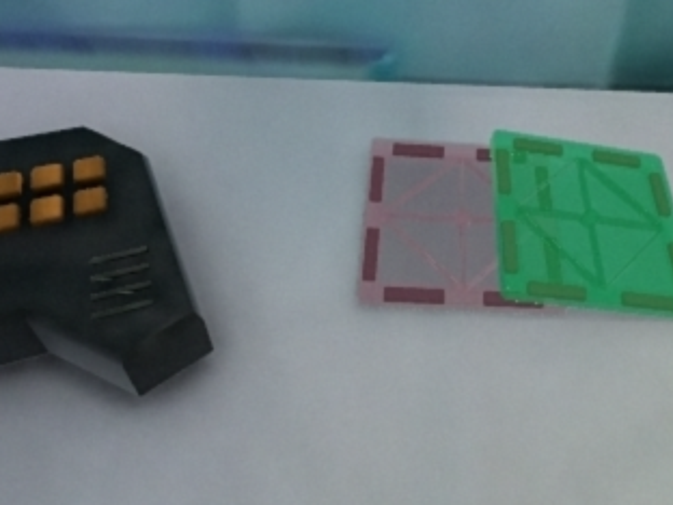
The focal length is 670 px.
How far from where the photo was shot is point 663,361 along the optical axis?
224mm

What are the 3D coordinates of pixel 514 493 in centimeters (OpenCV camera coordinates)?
(5.4, 6.9, 20.6)

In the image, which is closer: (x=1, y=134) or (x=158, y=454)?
(x=158, y=454)

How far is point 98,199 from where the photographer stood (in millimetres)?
226

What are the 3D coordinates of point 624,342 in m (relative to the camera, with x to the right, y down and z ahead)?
(0.101, 0.031, 0.229)

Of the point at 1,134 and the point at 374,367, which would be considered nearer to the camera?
the point at 374,367

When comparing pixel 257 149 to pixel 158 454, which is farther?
pixel 257 149

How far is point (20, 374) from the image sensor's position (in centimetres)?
23.4

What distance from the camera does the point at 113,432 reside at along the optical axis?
223 millimetres

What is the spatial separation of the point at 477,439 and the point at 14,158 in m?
0.173

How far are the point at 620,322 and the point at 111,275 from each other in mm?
166

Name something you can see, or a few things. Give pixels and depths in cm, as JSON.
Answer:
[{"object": "green tile", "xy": [620, 257], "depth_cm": 23.5}, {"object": "pink magnetic tile", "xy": [434, 195], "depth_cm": 25.7}]

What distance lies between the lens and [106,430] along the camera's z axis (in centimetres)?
22.4

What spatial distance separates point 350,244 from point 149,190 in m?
0.071

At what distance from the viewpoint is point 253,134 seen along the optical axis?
286 mm

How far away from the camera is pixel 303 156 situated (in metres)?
0.279

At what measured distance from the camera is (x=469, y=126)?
28.6 centimetres

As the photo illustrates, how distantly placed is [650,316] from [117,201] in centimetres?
18.4
